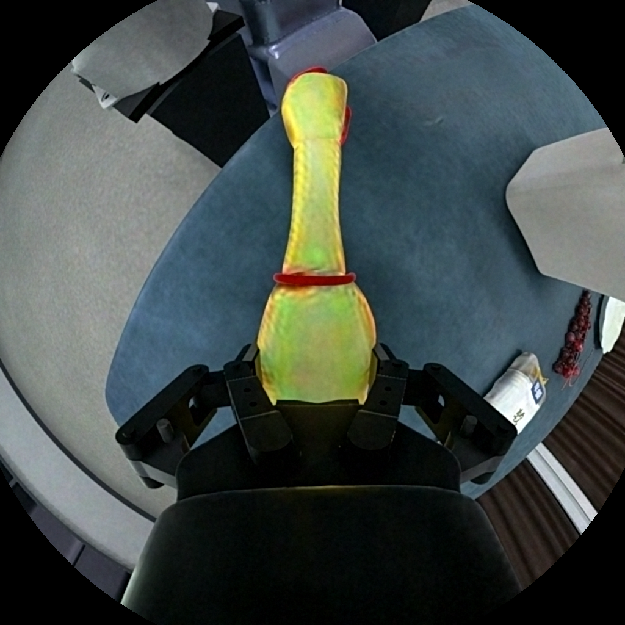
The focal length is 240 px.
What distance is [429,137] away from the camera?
16.5cm

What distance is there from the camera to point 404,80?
0.147 metres

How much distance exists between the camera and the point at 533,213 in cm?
14.7

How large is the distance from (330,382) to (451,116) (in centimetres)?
27.1

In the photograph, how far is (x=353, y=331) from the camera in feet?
0.391

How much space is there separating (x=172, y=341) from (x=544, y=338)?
1.551ft

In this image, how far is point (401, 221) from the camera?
0.624ft

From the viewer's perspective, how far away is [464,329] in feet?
0.716

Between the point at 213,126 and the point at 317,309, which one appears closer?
the point at 317,309

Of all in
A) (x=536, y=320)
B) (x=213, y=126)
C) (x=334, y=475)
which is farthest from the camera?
(x=213, y=126)

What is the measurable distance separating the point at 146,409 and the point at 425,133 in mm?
281

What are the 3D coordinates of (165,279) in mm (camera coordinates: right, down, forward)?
(-144, -33, 203)

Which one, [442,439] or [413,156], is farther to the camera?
[413,156]

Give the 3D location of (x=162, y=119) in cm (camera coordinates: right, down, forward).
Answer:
(-17.2, -22.2, 17.4)

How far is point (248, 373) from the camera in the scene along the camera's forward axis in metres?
0.101

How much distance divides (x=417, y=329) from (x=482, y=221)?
131 millimetres

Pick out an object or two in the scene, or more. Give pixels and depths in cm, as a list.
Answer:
- dark red grapes (581,334): 19.7 cm
- yellow rubber chicken (303,354): 11.5 cm

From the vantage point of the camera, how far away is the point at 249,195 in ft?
0.604
